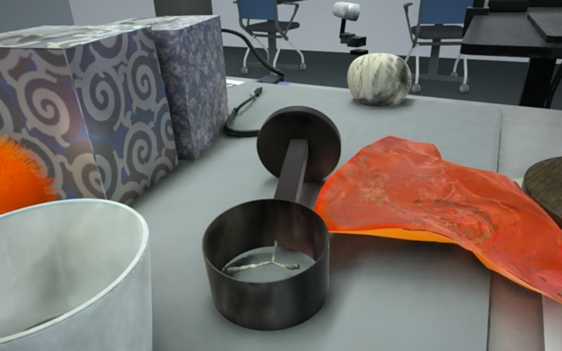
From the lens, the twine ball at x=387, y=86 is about 536 mm away.
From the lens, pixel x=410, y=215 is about 247 mm away.
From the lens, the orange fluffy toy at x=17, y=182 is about 222 mm away.
